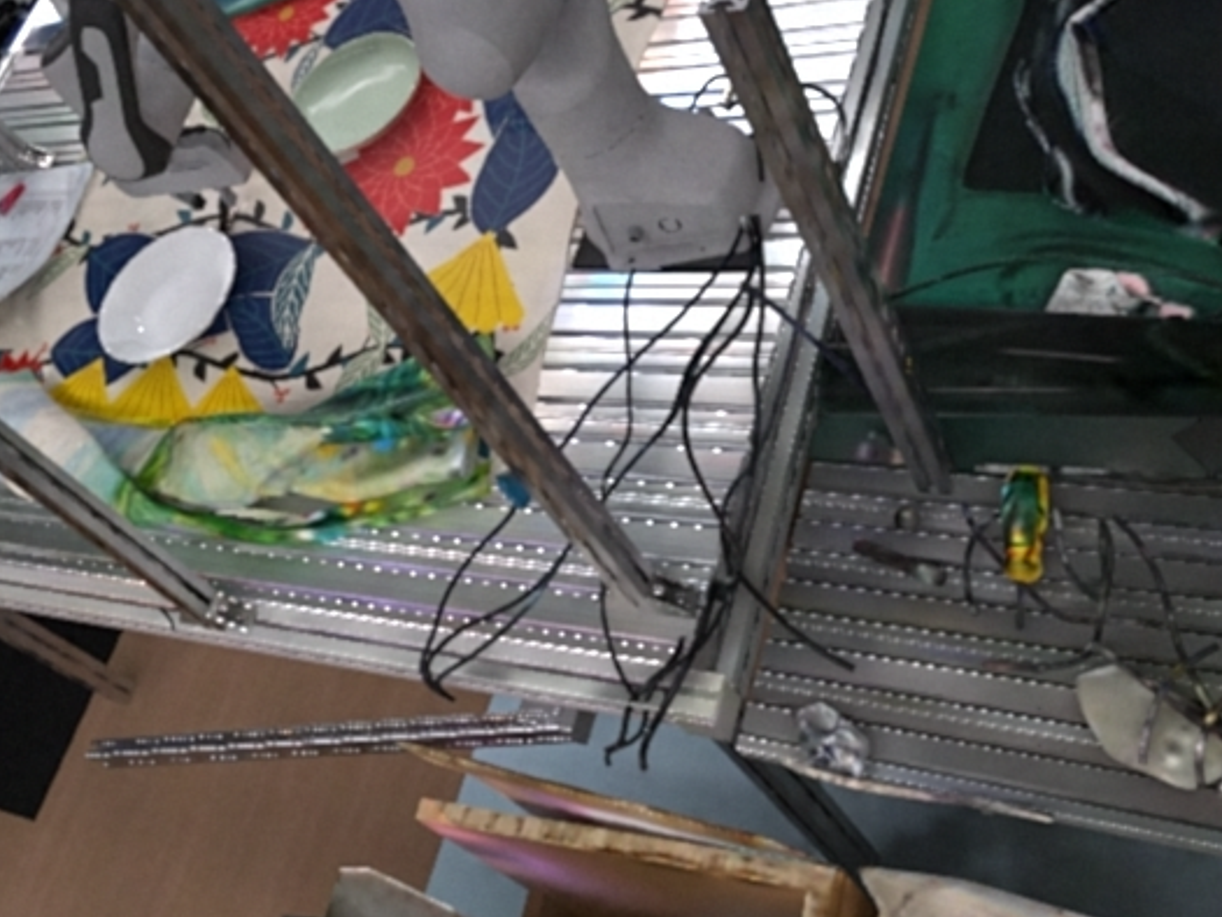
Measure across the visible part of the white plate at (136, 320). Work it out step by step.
Real span: about 20.1 cm
Opposite edges: (109, 353), (225, 237)
Apparent span = sqrt((225 - 109)^2 + (353 - 237)^2) = 164 px
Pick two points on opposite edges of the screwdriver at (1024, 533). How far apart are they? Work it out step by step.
Real span: about 9.8 cm
Opposite edges: (1024, 467), (1024, 581)
Apparent span = 581 - 467 = 114 px
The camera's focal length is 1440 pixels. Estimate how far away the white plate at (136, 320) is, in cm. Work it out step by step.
Distance from the camera = focal length * real span / apparent span = 1440 * 20.1 / 164 = 176.5 cm
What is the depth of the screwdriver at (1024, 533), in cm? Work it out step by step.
Distance from the camera = focal length * real span / apparent span = 1440 * 9.8 / 114 = 123.8 cm
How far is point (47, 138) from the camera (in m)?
2.165
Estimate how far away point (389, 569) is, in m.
1.445
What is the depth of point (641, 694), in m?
1.232
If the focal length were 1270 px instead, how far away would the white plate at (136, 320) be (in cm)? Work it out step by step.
Distance from the camera = focal length * real span / apparent span = 1270 * 20.1 / 164 = 155.7 cm
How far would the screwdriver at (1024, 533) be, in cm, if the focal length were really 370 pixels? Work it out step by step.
Distance from the camera = focal length * real span / apparent span = 370 * 9.8 / 114 = 31.8 cm
